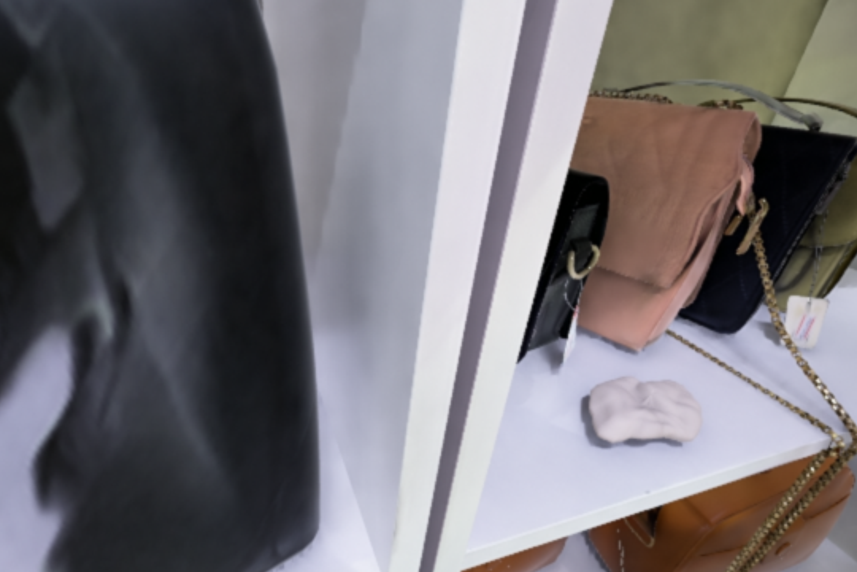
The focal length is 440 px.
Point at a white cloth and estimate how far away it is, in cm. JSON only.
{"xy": [641, 401], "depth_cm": 26.8}
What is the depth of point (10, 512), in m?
0.110
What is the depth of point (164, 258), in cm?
9.8
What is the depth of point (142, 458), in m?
0.120
